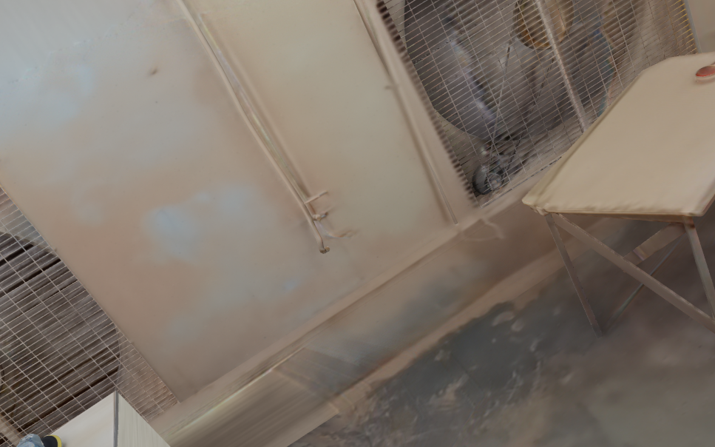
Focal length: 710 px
Input: Camera-to-beige rectangular slab located at (574,191) range? Answer in feet. A rough figure will do.
Output: 9 feet
Input: How far is the spot at pixel (183,146) from me, looking through this camera? Answer in feet. A rough figure will do.
Output: 10 feet
Input: Tell me the distance from the camera to the spot at pixel (132,249). Answer in feet. A rough figure will do.
Output: 10 feet
Input: Under 20 feet from the camera, the spot at pixel (214,394)?
Output: yes
